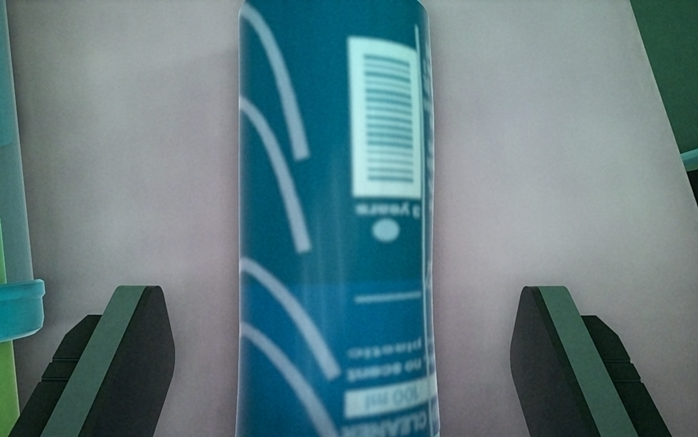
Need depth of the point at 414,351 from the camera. That's 111 millimetres.
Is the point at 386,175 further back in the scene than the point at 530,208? no
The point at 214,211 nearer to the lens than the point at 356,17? no
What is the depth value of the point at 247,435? Roughly 114 millimetres from the viewpoint.
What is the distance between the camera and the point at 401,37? That's 113 millimetres.
